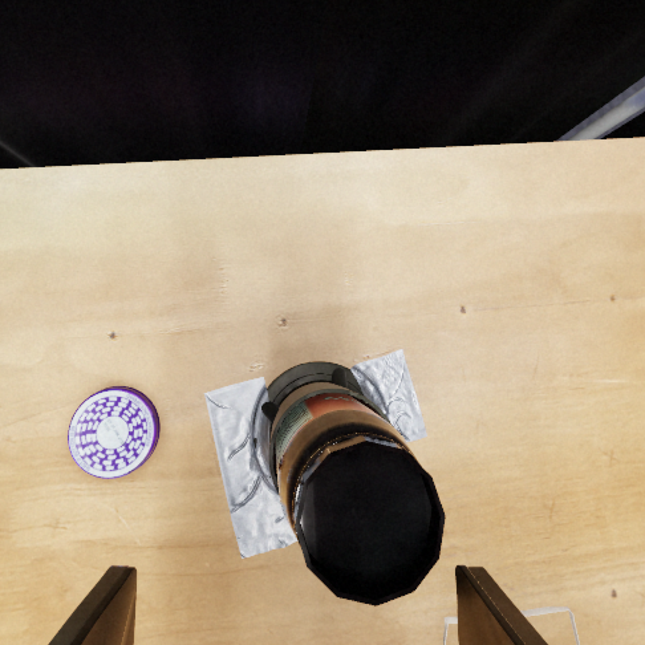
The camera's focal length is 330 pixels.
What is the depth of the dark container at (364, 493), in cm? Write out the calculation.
True size ~ 6.0 cm
Endpoints: (289, 526), (423, 468)
Size in pixels = sqrt((423 - 289)**2 + (526 - 468)**2) = 146 px
Distance = focal length * true size / size in pixels = 330 * 6.0 / 146 = 13.6 cm
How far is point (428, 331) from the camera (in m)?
0.281
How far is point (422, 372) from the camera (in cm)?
27.6
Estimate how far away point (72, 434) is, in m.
0.250
